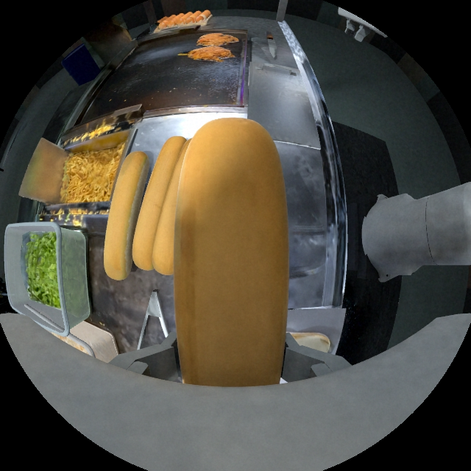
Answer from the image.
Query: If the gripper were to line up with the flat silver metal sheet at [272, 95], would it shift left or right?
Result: right
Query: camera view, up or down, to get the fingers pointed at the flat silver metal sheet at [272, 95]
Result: up
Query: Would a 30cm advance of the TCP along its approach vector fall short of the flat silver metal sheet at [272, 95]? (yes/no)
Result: No.
